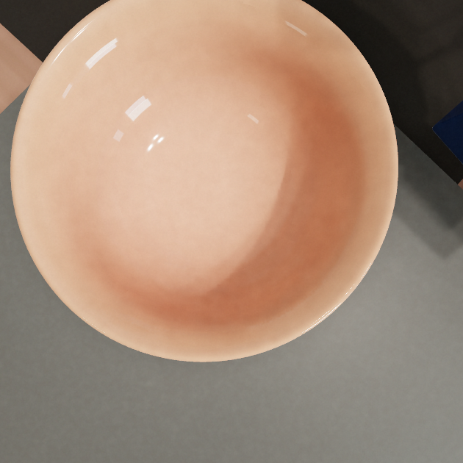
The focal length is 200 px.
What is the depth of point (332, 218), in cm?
6.5
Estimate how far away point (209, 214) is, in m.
0.09
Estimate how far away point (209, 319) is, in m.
0.06
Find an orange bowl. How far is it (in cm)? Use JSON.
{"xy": [256, 167], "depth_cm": 8.9}
